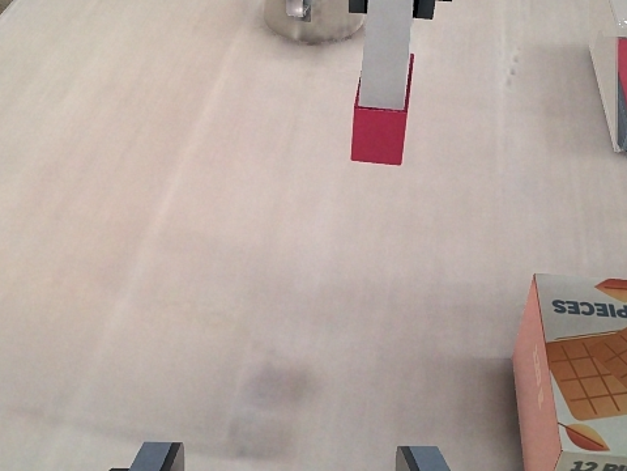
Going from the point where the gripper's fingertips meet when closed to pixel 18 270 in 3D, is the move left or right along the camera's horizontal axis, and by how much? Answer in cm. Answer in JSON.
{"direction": "left", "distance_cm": 14.4}

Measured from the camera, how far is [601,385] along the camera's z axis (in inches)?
12.11

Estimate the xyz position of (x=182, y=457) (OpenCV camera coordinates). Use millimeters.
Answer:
(-23, 39, 149)

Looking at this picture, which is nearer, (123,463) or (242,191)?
(123,463)

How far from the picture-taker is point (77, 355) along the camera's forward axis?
381 millimetres

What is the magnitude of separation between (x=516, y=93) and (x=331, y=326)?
0.773 ft

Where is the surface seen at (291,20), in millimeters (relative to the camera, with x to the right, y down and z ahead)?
(-15, -148, 583)

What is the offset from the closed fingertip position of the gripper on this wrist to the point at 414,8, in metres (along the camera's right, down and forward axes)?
(0.036, -0.118, 0.118)

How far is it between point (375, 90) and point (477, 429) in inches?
6.27

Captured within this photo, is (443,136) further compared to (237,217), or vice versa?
(443,136)

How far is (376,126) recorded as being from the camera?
28.4 cm

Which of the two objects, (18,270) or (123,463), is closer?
(123,463)

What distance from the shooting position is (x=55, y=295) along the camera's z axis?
40.8 cm

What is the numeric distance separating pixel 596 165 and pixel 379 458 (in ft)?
0.79

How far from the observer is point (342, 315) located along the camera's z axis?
15.87 inches

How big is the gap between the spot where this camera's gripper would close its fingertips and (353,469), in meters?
0.20

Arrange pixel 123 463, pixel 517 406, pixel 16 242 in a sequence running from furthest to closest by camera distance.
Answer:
pixel 16 242
pixel 517 406
pixel 123 463

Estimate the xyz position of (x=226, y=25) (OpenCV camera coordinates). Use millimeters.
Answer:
(-63, -151, 608)

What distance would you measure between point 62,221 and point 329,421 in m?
0.19

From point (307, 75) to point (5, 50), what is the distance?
210 mm

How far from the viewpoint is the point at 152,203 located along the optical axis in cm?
46.1

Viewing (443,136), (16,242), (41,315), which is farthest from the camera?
(443,136)

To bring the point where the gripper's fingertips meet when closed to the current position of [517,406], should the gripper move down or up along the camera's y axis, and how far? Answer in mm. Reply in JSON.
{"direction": "down", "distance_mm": 25}

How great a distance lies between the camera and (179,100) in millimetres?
536

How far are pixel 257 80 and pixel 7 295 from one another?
22.7 cm

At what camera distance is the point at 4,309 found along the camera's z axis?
15.76 inches

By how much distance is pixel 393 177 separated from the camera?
1.583 feet
